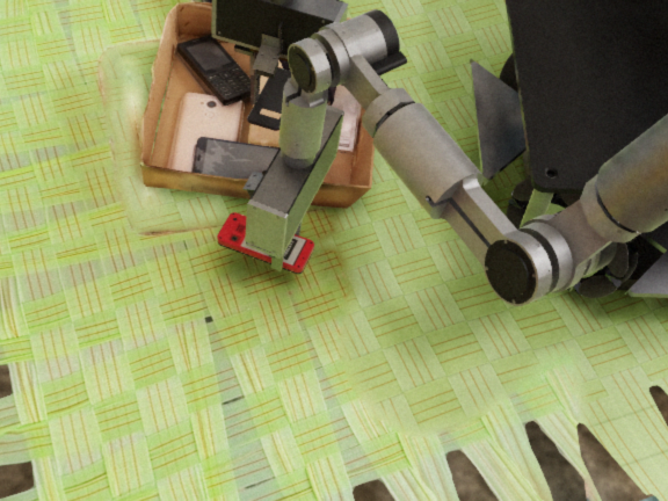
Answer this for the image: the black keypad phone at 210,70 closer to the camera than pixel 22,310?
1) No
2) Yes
1
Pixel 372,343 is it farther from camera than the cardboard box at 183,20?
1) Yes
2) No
2
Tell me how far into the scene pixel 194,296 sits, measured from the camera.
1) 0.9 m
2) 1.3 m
2
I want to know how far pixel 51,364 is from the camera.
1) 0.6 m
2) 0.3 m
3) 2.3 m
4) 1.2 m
4
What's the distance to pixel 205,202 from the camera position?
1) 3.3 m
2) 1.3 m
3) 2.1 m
2
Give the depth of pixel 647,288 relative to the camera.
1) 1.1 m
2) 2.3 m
1
